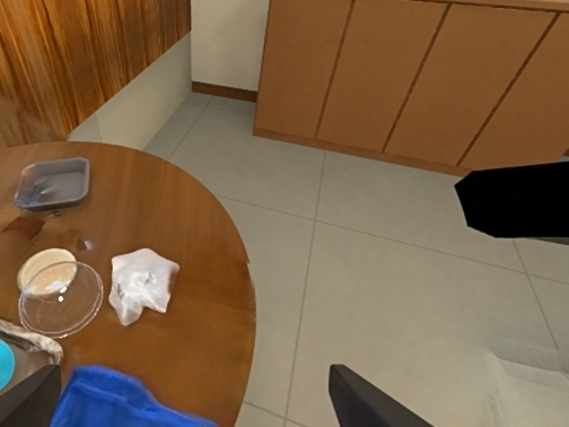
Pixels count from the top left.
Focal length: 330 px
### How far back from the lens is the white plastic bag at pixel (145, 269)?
38.3 centimeters

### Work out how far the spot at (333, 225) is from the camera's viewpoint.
160.3 centimeters

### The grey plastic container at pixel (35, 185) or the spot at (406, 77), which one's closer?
the grey plastic container at pixel (35, 185)

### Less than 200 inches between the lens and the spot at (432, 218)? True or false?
true

